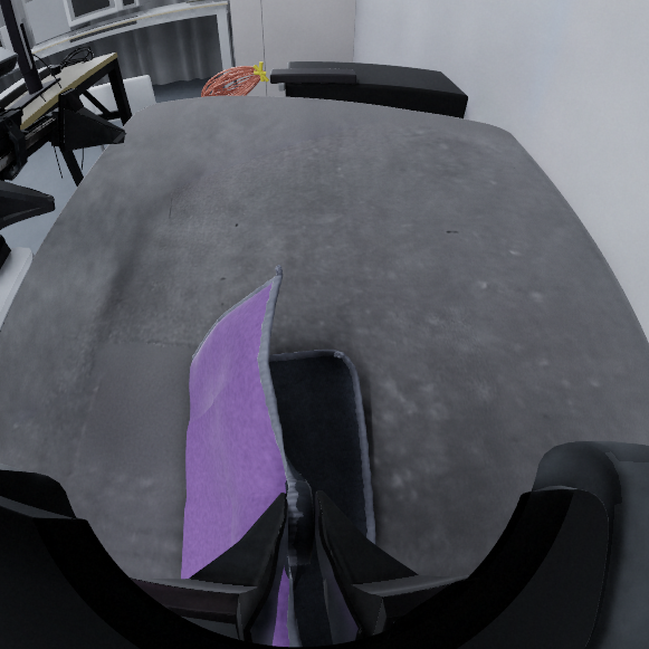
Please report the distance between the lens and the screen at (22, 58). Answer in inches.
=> 18.8 inches
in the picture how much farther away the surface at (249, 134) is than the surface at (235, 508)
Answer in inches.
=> 11.7 inches
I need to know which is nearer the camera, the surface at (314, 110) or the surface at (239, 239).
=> the surface at (239, 239)
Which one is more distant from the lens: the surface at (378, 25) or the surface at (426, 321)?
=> the surface at (378, 25)
